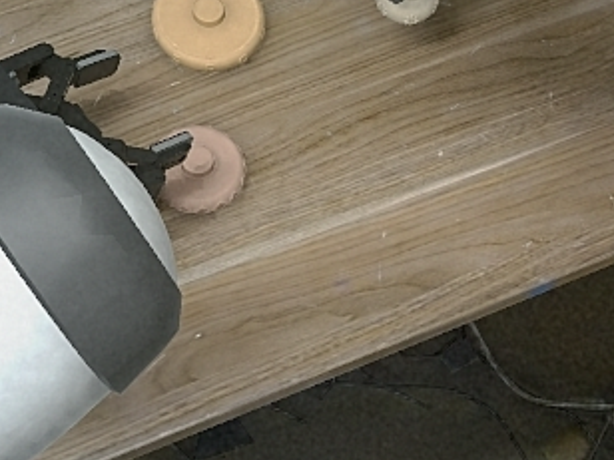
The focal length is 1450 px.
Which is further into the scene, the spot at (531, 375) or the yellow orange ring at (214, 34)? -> spot at (531, 375)
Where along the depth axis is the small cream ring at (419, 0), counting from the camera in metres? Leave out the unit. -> 1.16
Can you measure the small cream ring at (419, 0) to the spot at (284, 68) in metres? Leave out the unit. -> 0.14
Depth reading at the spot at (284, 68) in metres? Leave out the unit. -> 1.23
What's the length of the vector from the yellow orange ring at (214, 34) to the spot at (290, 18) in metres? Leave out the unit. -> 0.07
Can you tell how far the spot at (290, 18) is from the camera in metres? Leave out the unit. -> 1.25
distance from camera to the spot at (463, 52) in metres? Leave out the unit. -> 1.24
